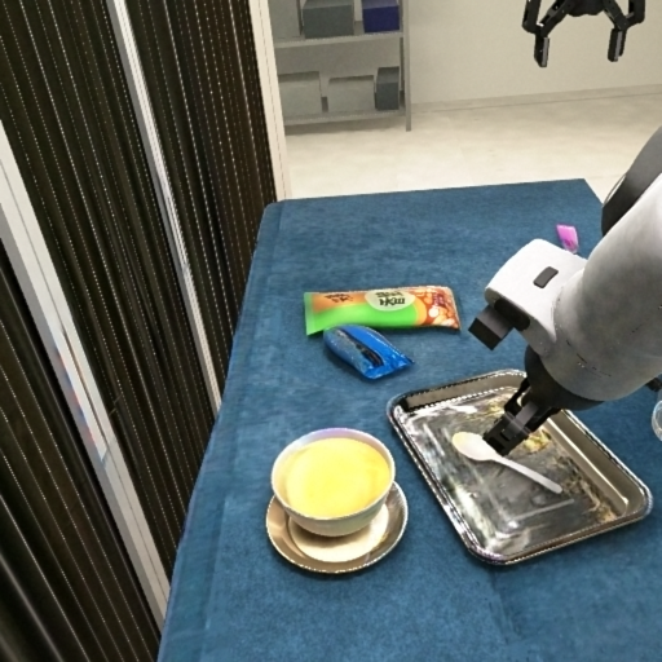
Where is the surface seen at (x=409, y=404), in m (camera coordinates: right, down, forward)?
(0.094, 0.088, 0.815)

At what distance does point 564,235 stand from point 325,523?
2.371ft

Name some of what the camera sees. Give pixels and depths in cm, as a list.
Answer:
- white spoon (467,442): 75.7 cm
- blue snack bag (366,349): 87.9 cm

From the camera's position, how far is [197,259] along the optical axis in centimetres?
144.2

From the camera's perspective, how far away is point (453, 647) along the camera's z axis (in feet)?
1.863

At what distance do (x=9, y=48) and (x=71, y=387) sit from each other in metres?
0.403

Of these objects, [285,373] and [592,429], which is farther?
[285,373]

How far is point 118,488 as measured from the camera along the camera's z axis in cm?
95.9

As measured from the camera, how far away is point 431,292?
975 millimetres

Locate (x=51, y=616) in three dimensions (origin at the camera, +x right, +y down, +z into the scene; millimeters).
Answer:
(-310, 316, 748)

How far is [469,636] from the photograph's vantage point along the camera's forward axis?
22.60 inches

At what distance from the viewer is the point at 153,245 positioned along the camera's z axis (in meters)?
1.233

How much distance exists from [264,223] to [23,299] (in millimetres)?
604

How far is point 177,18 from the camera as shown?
1.284m

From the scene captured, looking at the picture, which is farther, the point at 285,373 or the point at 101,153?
the point at 101,153

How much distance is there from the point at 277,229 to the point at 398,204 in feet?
0.798

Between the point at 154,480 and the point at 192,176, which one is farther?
the point at 192,176

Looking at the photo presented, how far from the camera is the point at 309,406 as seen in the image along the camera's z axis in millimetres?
841
